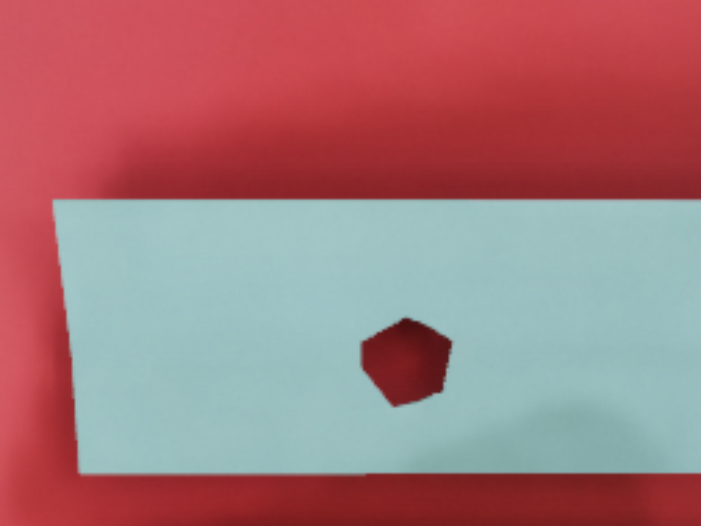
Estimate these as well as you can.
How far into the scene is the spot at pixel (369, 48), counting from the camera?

11.4 cm

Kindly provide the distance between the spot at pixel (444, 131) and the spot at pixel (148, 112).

2.4 cm

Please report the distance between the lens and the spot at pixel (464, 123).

11.5 cm

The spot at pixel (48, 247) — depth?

11.9 cm

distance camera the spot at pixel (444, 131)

11.5 cm

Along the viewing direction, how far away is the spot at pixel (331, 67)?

11.5 cm

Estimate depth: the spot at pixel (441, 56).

11.4 cm

